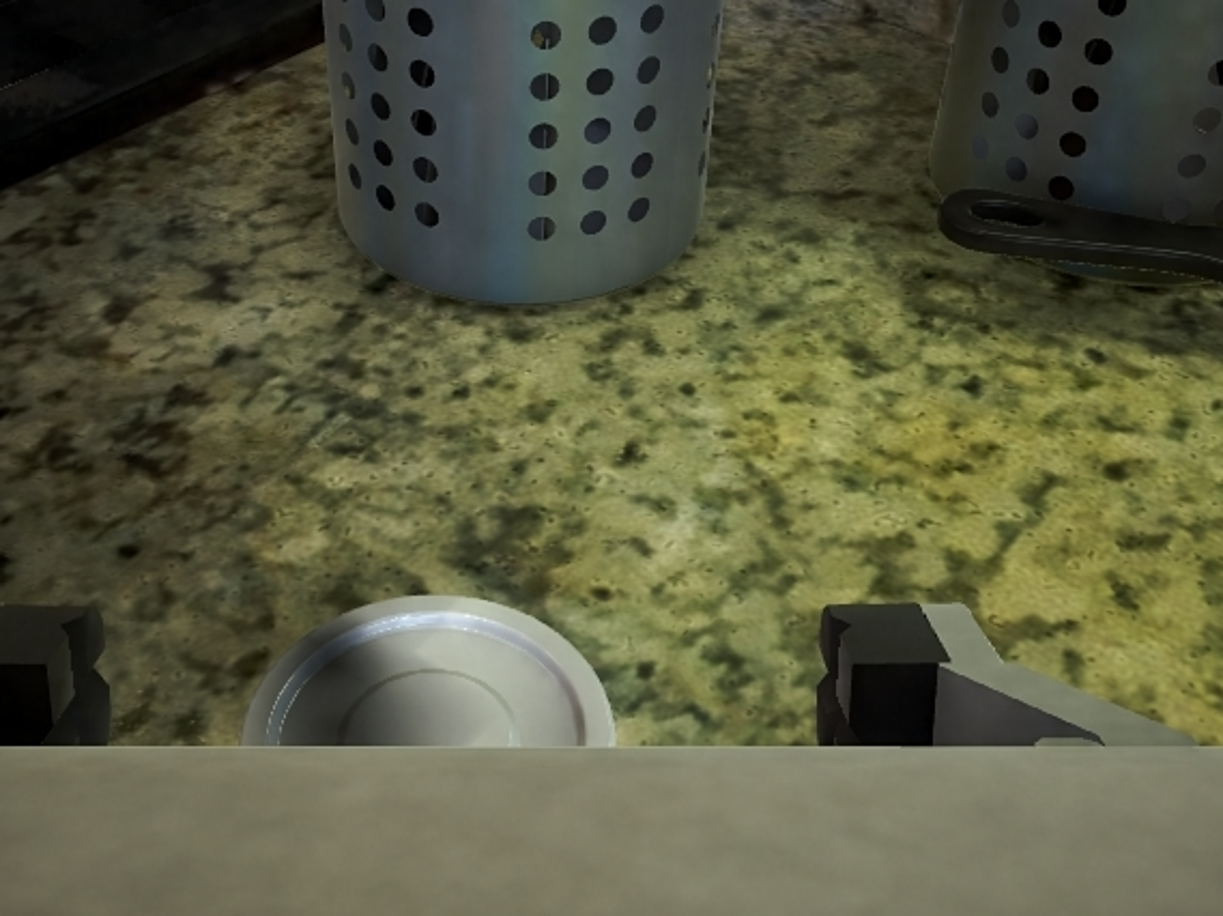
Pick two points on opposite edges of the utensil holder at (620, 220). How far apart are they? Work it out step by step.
Physical size: about 11.2 cm
Opposite edges: (329, 95), (713, 95)
Size in the image = 713 - 329 = 384 px
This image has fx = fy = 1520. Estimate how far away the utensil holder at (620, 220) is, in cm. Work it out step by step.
Distance from the camera = focal length * physical size / size in the image = 1520 * 11.2 / 384 = 44.3 cm
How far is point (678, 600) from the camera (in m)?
0.366
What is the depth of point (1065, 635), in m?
0.361
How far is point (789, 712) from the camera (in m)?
0.341
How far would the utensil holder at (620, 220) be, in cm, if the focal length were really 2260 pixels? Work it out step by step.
Distance from the camera = focal length * physical size / size in the image = 2260 * 11.2 / 384 = 65.9 cm
